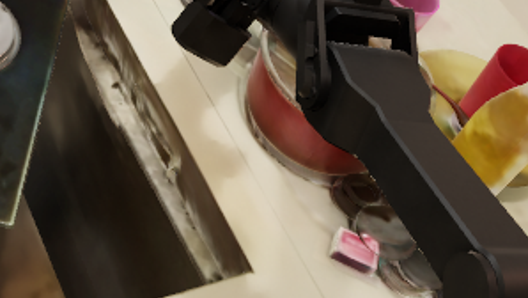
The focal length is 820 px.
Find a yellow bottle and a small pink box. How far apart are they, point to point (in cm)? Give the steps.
Yellow bottle: at (488, 135), depth ≈ 87.4 cm
Small pink box: at (348, 243), depth ≈ 90.6 cm
Difference in the image plane ≈ 18.7 cm
Depth difference = 90.6 - 87.4 = 3.2 cm
Straight-line distance = sqrt(difference in the image plane^2 + depth difference^2) = sqrt(18.7^2 + 3.2^2) = 19.0 cm
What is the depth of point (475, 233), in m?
0.406
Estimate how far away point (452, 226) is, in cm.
41.6
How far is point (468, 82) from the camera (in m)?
1.154
